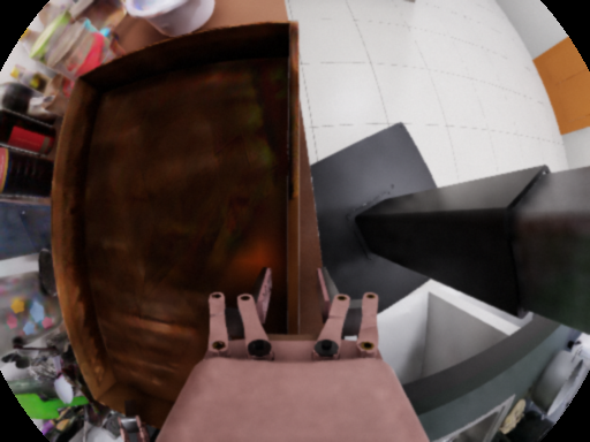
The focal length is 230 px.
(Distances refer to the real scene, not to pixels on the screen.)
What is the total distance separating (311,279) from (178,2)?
417mm

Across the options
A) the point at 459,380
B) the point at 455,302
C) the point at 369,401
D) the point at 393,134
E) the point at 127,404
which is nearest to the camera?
the point at 369,401

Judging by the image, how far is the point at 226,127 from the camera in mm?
251

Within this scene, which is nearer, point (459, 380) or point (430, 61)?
point (459, 380)

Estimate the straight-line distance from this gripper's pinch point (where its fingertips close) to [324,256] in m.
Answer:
0.540

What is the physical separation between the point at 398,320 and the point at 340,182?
0.759 meters

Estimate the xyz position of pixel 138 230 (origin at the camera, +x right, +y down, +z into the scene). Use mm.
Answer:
(-206, 13, 252)

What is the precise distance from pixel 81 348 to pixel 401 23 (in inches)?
81.33

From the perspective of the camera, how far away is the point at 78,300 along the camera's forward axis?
0.733 ft

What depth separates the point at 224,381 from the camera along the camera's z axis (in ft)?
0.199

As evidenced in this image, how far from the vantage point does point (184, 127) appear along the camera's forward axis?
0.824 feet

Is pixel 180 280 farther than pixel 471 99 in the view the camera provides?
No

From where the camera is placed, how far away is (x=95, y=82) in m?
0.213

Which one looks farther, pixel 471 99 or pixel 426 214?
pixel 471 99

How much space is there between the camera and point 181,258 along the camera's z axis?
0.829ft

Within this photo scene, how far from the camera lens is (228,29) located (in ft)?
0.618

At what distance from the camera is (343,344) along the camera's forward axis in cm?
9.4

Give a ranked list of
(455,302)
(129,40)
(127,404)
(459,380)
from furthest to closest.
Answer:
(455,302)
(459,380)
(129,40)
(127,404)

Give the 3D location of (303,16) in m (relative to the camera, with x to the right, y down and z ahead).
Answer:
(0.054, -1.289, 1.027)

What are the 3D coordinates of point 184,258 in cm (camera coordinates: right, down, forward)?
(-13.4, 4.6, 25.3)

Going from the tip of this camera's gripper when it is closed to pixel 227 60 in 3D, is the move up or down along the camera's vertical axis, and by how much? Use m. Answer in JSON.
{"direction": "up", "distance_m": 0.271}

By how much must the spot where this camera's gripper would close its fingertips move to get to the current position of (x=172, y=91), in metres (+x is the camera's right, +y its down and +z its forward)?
(-0.171, -0.232, 0.055)

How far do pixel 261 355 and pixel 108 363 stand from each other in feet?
1.369

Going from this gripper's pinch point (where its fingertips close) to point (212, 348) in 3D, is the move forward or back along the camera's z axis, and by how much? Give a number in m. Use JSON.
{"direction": "back", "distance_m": 0.113}

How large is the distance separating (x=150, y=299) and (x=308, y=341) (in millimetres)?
260

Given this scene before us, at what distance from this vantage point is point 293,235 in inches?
7.34

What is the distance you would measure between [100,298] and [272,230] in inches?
11.97
